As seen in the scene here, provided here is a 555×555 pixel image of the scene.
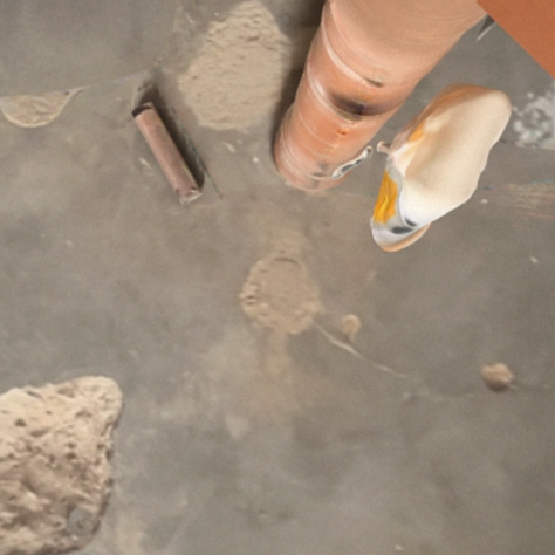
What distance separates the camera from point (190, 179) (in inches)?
30.99

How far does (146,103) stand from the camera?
2.578 ft

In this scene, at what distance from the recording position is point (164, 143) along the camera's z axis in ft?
2.573

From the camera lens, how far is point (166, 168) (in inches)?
30.95

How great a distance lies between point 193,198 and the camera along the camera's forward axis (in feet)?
2.644

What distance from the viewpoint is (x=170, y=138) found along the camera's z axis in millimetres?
790

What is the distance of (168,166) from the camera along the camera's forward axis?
30.91 inches

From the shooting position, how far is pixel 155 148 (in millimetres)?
786
